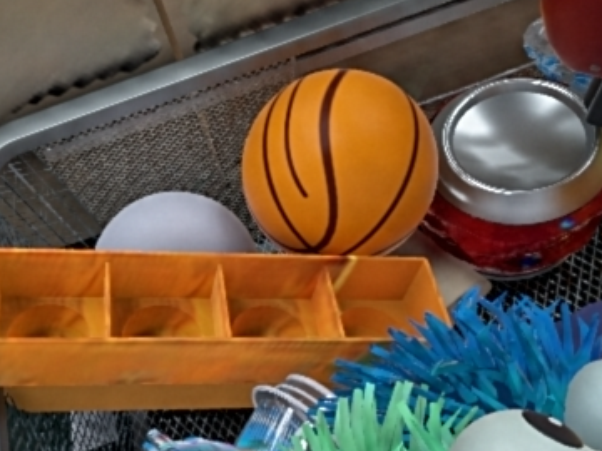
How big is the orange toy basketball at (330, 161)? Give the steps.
Physical size: about 5.6 cm
Opposite edges: (242, 160), (437, 164)
Apparent size = sqrt((437 - 242)^2 + (164 - 160)^2) = 195 px
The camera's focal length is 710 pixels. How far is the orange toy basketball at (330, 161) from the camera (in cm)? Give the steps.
Distance = focal length * physical size / apparent size = 710 * 5.6 / 195 = 20.4 cm
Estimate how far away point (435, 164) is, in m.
0.21
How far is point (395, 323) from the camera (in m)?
0.22
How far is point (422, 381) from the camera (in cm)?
17.4
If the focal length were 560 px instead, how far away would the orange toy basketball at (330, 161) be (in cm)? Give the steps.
Distance = focal length * physical size / apparent size = 560 * 5.6 / 195 = 16.1 cm
